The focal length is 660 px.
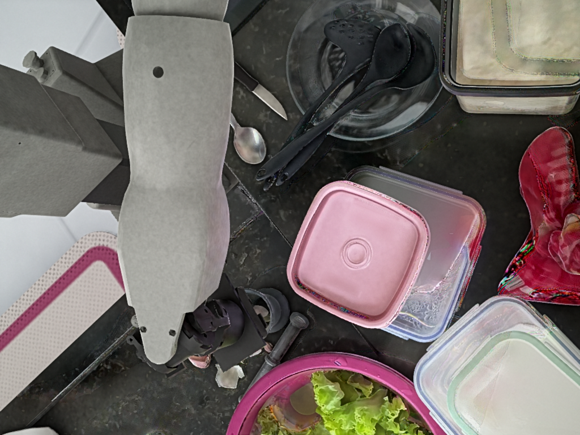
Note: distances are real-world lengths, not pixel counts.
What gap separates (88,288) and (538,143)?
1625 millimetres

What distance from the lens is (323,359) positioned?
83.6 cm

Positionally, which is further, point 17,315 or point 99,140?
point 17,315

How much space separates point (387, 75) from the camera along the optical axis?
870 millimetres

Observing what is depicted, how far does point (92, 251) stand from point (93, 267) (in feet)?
0.17

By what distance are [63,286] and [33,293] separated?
0.12 m

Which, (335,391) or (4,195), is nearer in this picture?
(335,391)

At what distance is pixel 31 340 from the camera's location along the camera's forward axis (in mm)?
2133

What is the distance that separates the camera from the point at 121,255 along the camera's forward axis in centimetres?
63.7

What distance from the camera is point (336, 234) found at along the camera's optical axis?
0.73 meters

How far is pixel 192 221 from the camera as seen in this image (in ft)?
2.03

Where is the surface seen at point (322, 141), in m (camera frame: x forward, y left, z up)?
(0.874, -0.043, 0.101)

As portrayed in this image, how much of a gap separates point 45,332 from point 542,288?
174.9 cm

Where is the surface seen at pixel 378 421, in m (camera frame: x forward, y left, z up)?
(0.827, -0.110, -0.255)

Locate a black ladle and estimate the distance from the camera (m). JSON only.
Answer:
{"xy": [417, 70], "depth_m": 0.854}

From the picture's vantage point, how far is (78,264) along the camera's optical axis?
2087 millimetres

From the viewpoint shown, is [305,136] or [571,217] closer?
[571,217]

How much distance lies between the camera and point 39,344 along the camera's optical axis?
2122 millimetres

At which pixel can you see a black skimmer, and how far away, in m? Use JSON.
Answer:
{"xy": [356, 58], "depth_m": 0.893}
